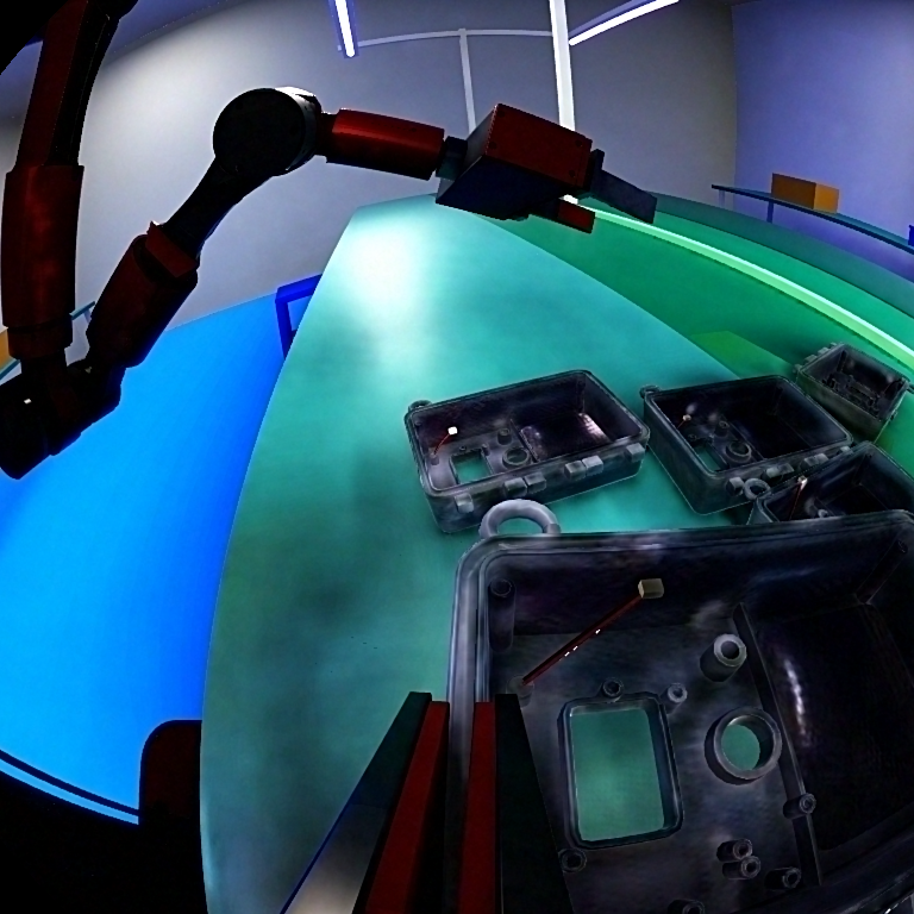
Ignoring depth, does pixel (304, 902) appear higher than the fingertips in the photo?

no

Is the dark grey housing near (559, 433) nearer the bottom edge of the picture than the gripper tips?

no

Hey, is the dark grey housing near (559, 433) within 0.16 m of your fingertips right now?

no

